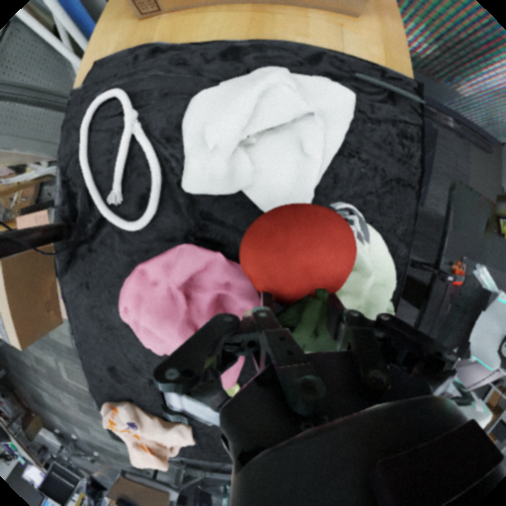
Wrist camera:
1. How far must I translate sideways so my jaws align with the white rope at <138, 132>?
18.9cm left
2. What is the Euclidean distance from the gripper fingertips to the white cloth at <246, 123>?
18.4cm
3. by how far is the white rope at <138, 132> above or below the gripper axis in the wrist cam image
17.7cm up
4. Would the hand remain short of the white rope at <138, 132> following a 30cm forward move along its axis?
no
